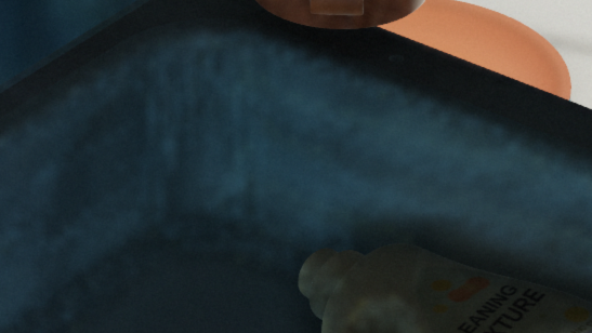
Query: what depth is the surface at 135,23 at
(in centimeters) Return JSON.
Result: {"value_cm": 105.9}
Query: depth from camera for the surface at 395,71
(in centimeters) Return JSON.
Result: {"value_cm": 104.0}
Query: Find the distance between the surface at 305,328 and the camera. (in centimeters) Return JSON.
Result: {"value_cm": 104.9}
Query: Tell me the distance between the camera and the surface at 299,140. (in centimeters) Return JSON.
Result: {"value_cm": 105.8}
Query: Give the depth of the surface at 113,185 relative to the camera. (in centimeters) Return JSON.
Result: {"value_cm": 105.6}
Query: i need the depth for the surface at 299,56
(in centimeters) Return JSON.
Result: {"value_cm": 105.0}
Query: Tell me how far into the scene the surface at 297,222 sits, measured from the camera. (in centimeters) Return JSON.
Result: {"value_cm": 106.9}
